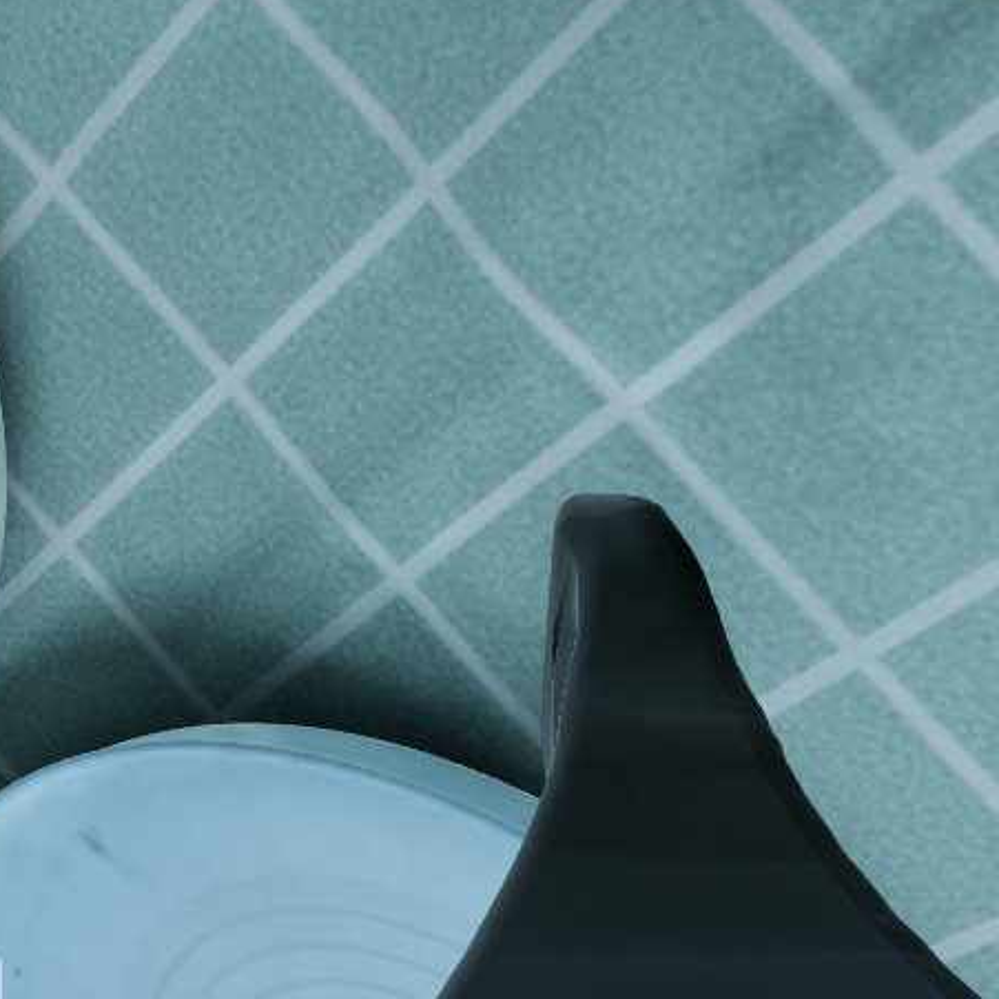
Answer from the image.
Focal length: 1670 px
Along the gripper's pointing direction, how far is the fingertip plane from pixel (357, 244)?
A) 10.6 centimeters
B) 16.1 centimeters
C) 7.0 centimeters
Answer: A
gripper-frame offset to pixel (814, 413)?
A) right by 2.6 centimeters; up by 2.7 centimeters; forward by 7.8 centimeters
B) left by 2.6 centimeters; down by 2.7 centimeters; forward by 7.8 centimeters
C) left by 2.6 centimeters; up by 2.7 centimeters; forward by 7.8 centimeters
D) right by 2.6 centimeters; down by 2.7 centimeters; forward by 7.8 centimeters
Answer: D
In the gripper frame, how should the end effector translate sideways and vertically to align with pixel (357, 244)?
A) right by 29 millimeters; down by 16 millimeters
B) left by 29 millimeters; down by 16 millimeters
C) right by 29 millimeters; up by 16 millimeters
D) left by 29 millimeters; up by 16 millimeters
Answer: B
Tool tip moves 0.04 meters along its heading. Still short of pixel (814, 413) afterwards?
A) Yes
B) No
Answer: A
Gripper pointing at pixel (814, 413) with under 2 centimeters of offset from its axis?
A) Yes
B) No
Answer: B
